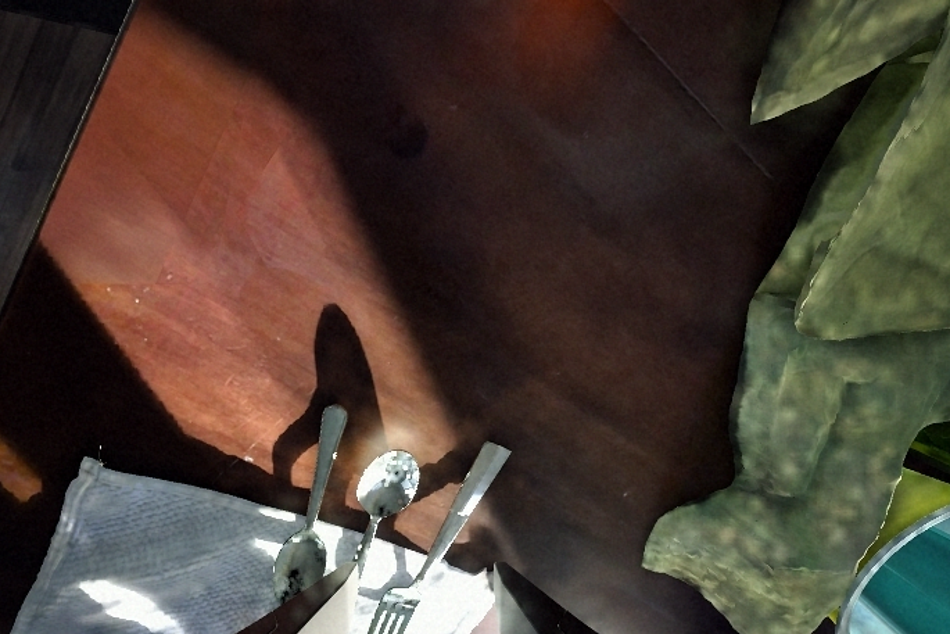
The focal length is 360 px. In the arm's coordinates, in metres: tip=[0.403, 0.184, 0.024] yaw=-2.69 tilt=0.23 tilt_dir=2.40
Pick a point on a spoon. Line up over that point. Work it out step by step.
Spoon: at (390, 479)
Going straight down, the gripper lands at: (418, 418)
Error right in the picture ≈ -0.018 m
Error up in the picture ≈ -0.039 m
Picture right, in the arm's axes = (cos(yaw), sin(yaw)) = (cos(-2.69), sin(-2.69)) = (-0.900, -0.436)
Picture up, in the arm's axes = (-sin(yaw), cos(yaw)) = (0.436, -0.900)
Move = error right · picture right + error up · picture up = -0.018 · (-0.900, -0.436) + (-0.039) · (0.436, -0.900) = (-0.001, 0.043) m
Target = tip + move = (0.403, 0.184) + (-0.001, 0.043) = (0.402, 0.227) m
Length of the move = √((-0.001)² + 0.043²) = 0.043 m
Already lined up (within 0.02 m)? 0.043 ≥ 0.02, so no
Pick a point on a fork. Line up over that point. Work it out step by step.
Fork: at (463, 504)
Going straight down, the gripper lands at: (418, 418)
Error right in the picture ≈ 0.027 m
Error up in the picture ≈ -0.059 m
Picture right, in the arm's axes = (cos(yaw), sin(yaw)) = (cos(-2.69), sin(-2.69)) = (-0.900, -0.436)
Picture up, in the arm's axes = (-sin(yaw), cos(yaw)) = (0.436, -0.900)
Move = error right · picture right + error up · picture up = 0.027 · (-0.900, -0.436) + (-0.059) · (0.436, -0.900) = (-0.050, 0.041) m
Target = tip + move = (0.403, 0.184) + (-0.050, 0.041) = (0.353, 0.225) m
Length of the move = √((-0.050)² + 0.041²) = 0.065 m
Already lined up (within 0.02 m)? 0.065 ≥ 0.02, so no
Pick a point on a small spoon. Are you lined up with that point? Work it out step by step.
Small spoon: at (304, 569)
Going straight down, the gripper lands at: (418, 418)
Error right in the picture ≈ -0.075 m
Error up in the picture ≈ -0.100 m
Picture right, in the arm's axes = (cos(yaw), sin(yaw)) = (cos(-2.69), sin(-2.69)) = (-0.900, -0.436)
Picture up, in the arm's axes = (-sin(yaw), cos(yaw)) = (0.436, -0.900)
Move = error right · picture right + error up · picture up = -0.075 · (-0.900, -0.436) + (-0.100) · (0.436, -0.900) = (0.024, 0.123) m
Target = tip + move = (0.403, 0.184) + (0.024, 0.123) = (0.427, 0.307) m
Length of the move = √(0.024² + 0.123²) = 0.125 m
Lined up (within 0.02 m)? 0.125 ≥ 0.02, so no
